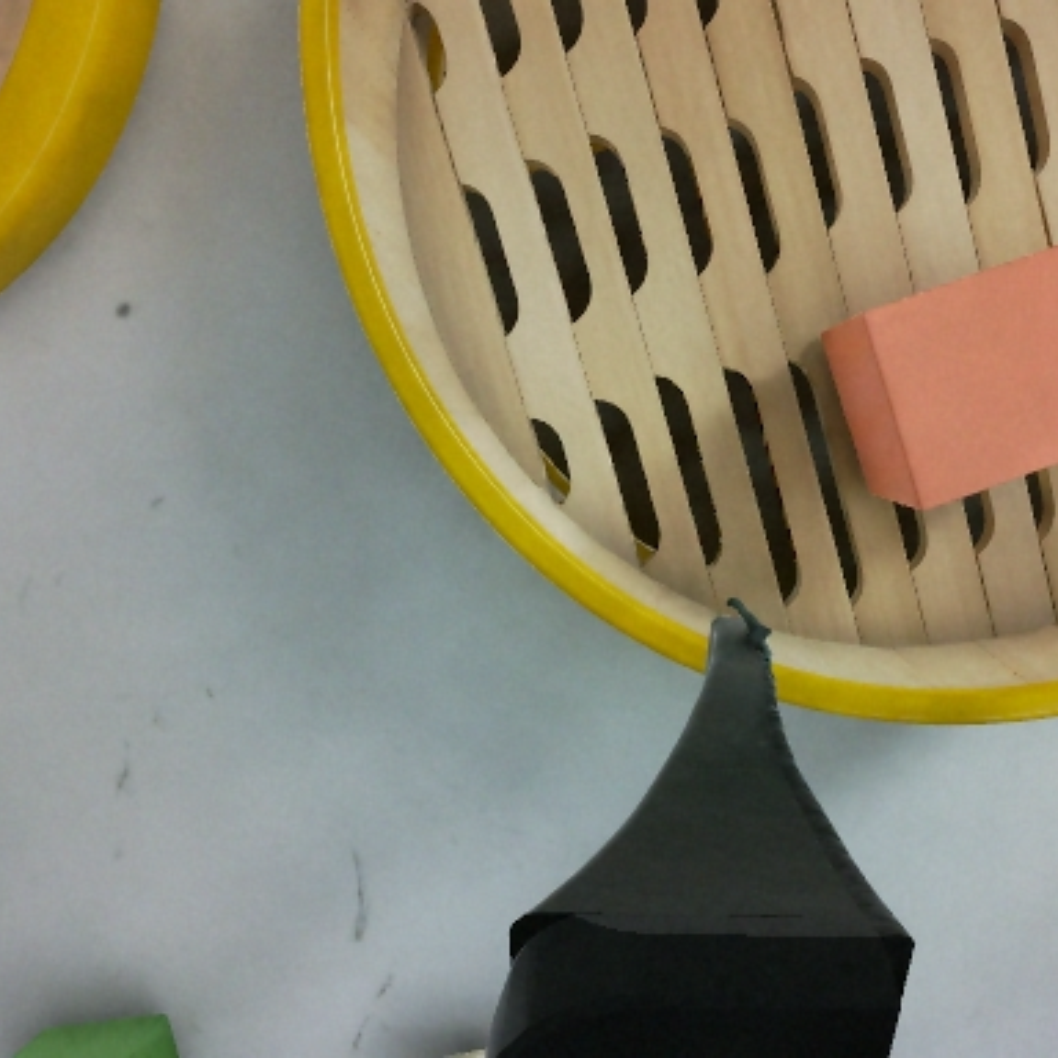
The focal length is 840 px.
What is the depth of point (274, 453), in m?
0.205
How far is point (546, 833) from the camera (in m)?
0.216
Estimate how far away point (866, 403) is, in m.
0.153
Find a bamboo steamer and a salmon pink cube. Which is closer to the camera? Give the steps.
Bamboo steamer: at (946, 613), depth ≈ 17.9 cm
Salmon pink cube: at (913, 376), depth ≈ 13.8 cm
Compare the depths: 13.8 < 17.9
Closer: salmon pink cube
